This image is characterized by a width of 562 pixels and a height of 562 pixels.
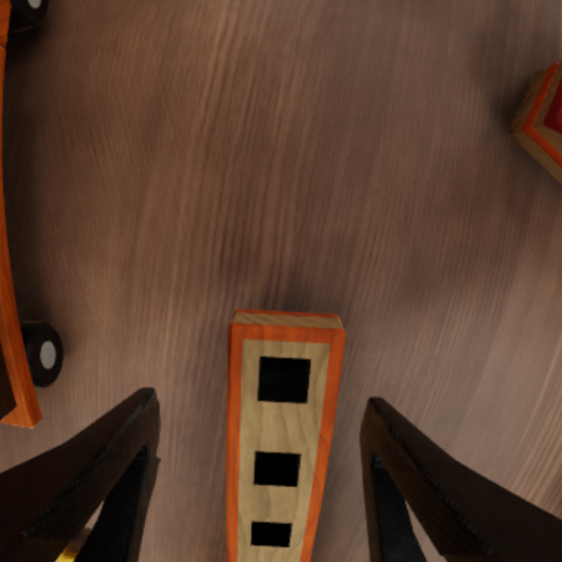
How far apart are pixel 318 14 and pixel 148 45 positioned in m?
0.06

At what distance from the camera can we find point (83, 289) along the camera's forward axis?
0.13m

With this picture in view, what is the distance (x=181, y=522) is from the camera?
153 mm

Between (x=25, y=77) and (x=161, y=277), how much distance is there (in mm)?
96

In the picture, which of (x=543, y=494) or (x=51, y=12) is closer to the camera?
(x=51, y=12)

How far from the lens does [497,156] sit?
0.12 metres

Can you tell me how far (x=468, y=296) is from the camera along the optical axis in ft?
0.43

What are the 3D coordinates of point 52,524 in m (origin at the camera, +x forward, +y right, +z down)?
(0.041, -0.031, 0.034)

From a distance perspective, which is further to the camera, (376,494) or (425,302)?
(425,302)

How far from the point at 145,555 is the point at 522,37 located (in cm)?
28.7

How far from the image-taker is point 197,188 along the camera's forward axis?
0.12m

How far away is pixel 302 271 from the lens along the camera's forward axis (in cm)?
12.8

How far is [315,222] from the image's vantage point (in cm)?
12.5

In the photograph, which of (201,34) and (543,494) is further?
(543,494)

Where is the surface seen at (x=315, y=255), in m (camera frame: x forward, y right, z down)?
(0.127, 0.011, -0.008)

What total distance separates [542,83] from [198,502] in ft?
0.69

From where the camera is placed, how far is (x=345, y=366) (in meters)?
0.14
